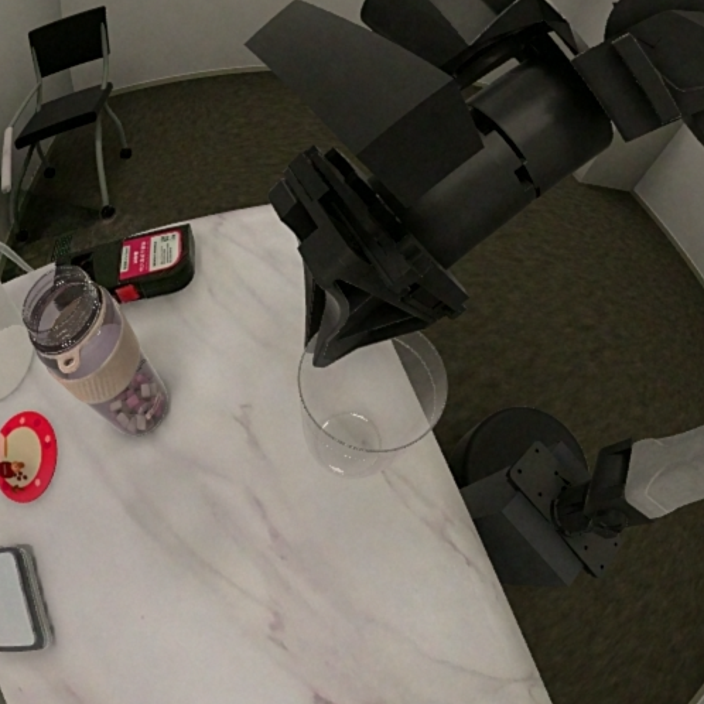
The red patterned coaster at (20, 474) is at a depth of 314 mm.
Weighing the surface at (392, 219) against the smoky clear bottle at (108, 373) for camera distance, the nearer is the surface at (392, 219).
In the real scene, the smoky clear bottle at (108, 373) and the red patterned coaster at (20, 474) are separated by 245 mm, point to point.
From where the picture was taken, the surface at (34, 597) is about 241 mm away.
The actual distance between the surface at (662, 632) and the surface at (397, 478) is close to 1610 mm.
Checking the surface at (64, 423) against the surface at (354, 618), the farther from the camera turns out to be the surface at (64, 423).
